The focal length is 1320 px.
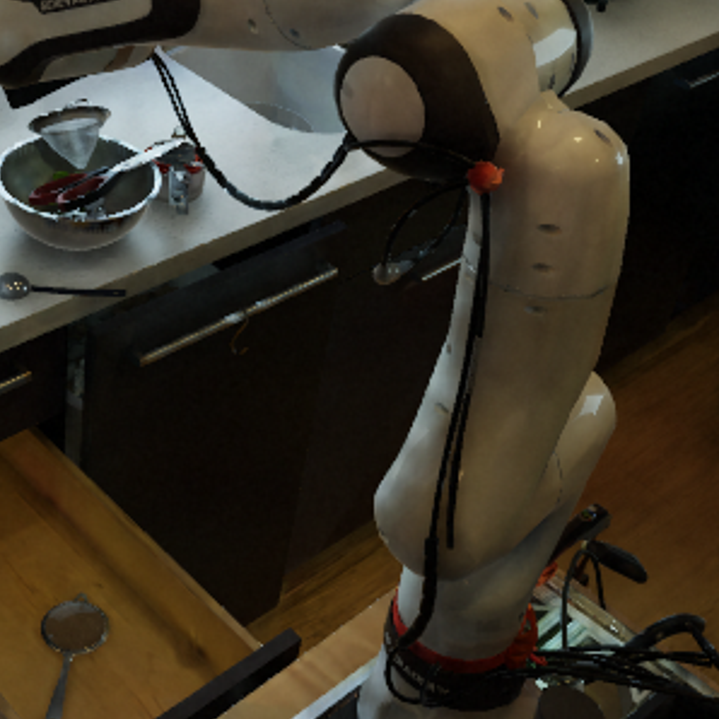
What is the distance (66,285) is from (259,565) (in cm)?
75.6

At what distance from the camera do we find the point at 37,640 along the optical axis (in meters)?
1.50

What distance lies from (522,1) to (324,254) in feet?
2.87

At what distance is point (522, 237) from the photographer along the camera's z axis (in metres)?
0.90

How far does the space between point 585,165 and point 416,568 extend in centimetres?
32.8

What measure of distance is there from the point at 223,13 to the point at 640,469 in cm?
203.1

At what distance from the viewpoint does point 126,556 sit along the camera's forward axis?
1.56 meters

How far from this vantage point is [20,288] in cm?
146.7

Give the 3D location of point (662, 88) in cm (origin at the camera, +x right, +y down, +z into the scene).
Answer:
(53.0, -47.8, 235.3)

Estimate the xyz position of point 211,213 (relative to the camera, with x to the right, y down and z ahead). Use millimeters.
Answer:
(-188, -186, 1666)

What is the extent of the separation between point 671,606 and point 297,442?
92.5 centimetres

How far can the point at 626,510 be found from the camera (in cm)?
271.6

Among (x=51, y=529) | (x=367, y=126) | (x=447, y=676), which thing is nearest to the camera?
(x=367, y=126)

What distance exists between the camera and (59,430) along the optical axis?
166.4cm

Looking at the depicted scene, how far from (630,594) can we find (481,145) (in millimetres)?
1821

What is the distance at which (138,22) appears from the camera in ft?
3.21

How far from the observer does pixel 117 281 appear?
153.1 centimetres

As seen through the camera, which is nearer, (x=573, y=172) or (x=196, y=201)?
(x=573, y=172)

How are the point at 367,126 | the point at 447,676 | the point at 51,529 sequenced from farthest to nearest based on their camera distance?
the point at 51,529 → the point at 447,676 → the point at 367,126

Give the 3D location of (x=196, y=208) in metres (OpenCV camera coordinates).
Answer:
(-0.207, -0.192, 1.670)

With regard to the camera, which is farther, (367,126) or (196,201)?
(196,201)

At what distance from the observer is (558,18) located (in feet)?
3.03
